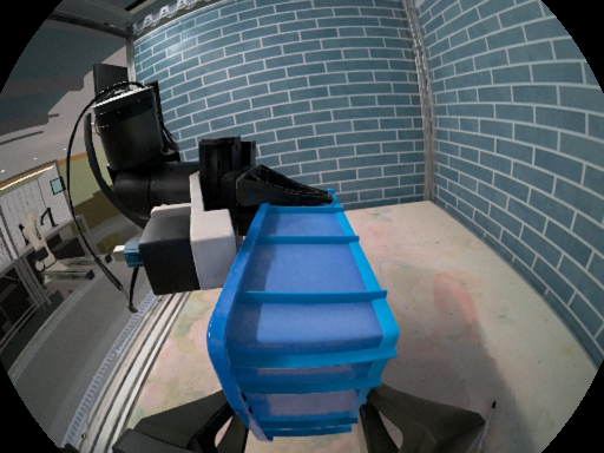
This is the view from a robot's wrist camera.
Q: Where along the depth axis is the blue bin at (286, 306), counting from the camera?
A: 7.8cm.
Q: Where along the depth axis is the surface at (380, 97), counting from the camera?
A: 62.5cm.
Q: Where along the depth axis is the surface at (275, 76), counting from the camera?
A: 60.4cm.
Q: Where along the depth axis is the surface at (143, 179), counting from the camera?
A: 16.2cm.
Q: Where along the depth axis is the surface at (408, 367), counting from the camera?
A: 23.4cm.
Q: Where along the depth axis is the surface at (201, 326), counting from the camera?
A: 35.8cm.
